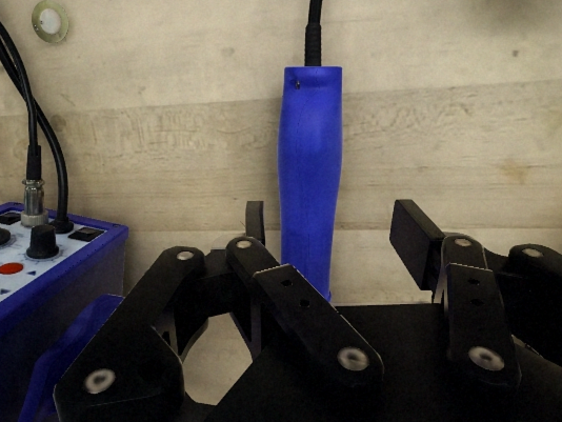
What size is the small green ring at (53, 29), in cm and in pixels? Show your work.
Actual size ≈ 2.7 cm
Edge pixels: (49, 0), (49, 42)
Size in pixels = 42 - 0 = 42 px
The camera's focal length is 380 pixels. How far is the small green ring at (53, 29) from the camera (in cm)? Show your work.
Depth = focal length * actual size / size in pixels = 380 * 2.7 / 42 = 24.4 cm
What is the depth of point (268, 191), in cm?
26.9
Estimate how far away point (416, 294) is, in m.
0.272
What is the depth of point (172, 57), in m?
0.256
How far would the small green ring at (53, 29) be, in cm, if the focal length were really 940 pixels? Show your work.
Depth = focal length * actual size / size in pixels = 940 * 2.7 / 42 = 60.4 cm
